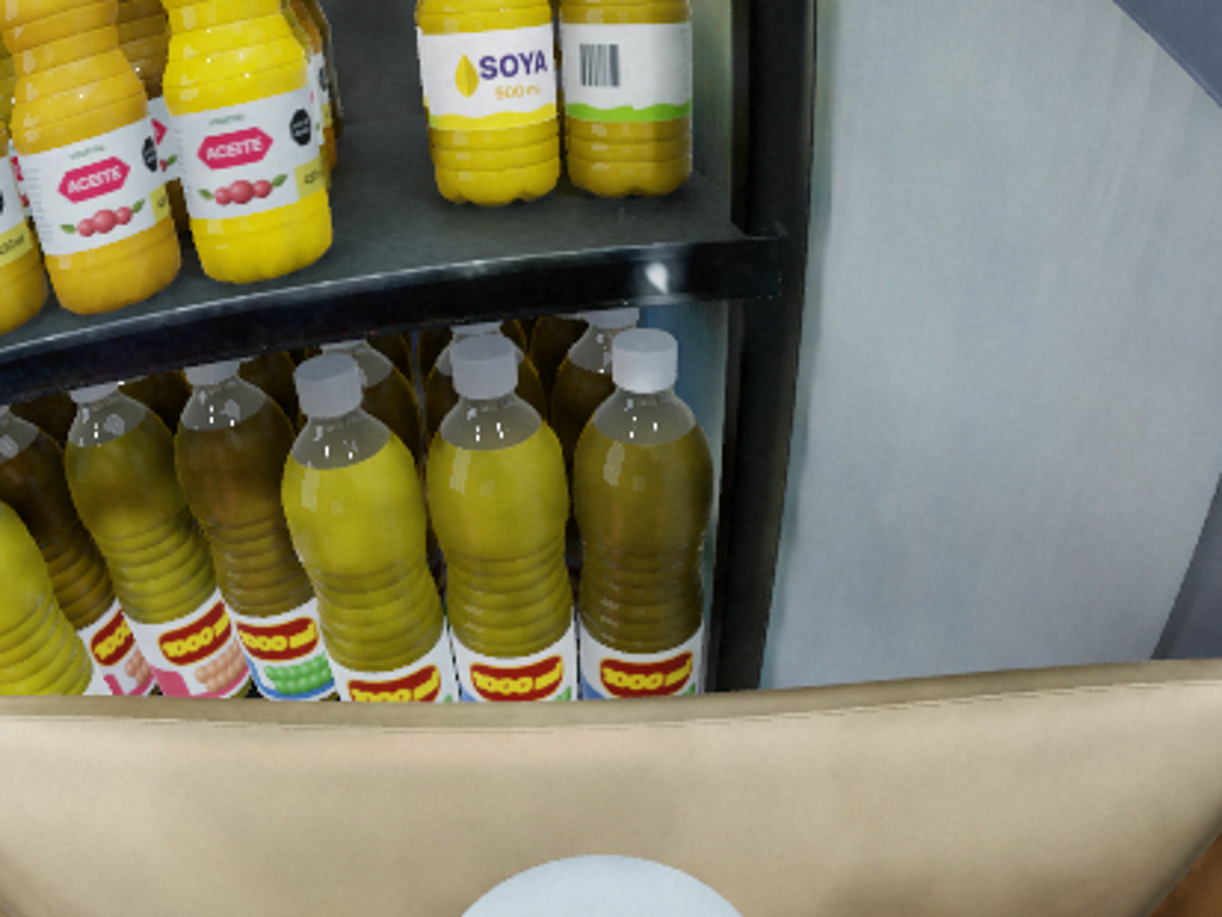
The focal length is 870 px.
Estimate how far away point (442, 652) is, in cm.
54.1
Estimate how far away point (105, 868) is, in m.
0.190
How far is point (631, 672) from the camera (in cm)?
52.5
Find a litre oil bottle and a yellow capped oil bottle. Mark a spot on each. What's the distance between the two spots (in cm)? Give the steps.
Litre oil bottle: at (655, 634), depth ≈ 50.5 cm
Yellow capped oil bottle: at (51, 31), depth ≈ 26.2 cm
Difference across the image ≈ 36.2 cm
Depth difference = 50.5 - 26.2 = 24.3 cm
Straight-line distance = √(difference across the image² + depth difference²) = √(36.2² + 24.3²) = 43.6 cm
